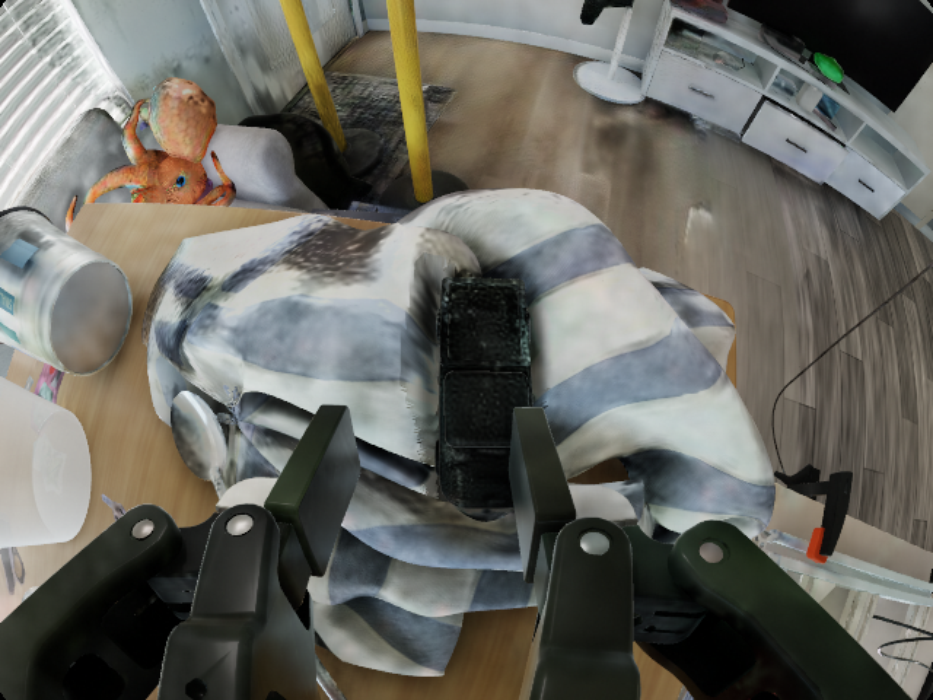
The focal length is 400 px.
Tell me the sideways distance I'd have to cover to line up with the silver metal cylinder located at (75,290). I need it in cm. left 18.8
Should the hand be moved left or right to match up with point (137,410)? left
Quick one: fingertip distance to point (478,442) (cm)? Leave out the unit. 1.5
Fingertips to point (417,404), what's the distance (cm)? Leave out the unit. 1.5
Give the along-axis distance from the fingertip plane to the silver metal cylinder located at (75,290). I need it in cm. Leave out the unit. 4.8
How far must the end effector move forward until its tips are level with point (137,410) (cm)? Leave out the unit. 5.4
in the cam frame, jaws up or down toward the silver metal cylinder located at (75,290) up
